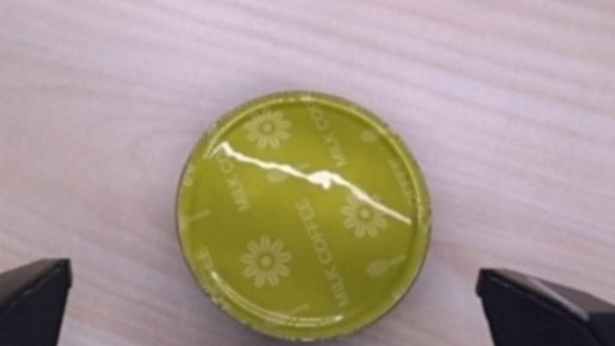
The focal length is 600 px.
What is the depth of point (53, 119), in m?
0.167
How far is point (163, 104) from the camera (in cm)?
16.9
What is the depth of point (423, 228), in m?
0.125
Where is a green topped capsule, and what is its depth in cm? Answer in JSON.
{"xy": [349, 242], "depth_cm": 12.1}
